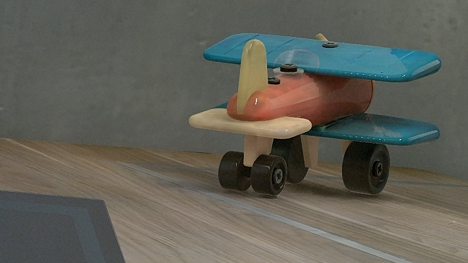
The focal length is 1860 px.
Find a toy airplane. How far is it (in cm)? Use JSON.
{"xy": [288, 102], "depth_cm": 183.4}
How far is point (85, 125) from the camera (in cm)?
227.4
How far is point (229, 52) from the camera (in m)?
1.95
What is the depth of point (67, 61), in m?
2.26
